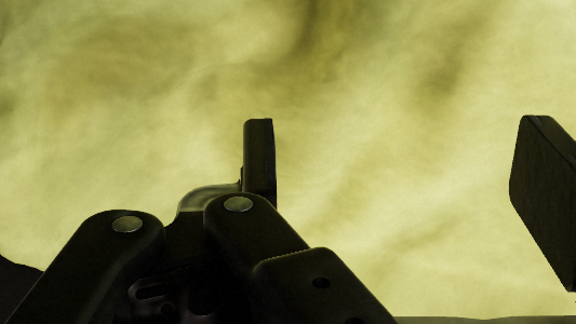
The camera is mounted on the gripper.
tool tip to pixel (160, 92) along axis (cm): 0.7
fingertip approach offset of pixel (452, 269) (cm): 3.1
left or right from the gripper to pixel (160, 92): left
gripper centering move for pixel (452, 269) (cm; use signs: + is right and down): [2.8, 5.5]
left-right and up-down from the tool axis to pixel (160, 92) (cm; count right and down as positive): [-5.4, -1.0]
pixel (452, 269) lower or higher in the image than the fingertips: lower
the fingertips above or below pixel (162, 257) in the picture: above
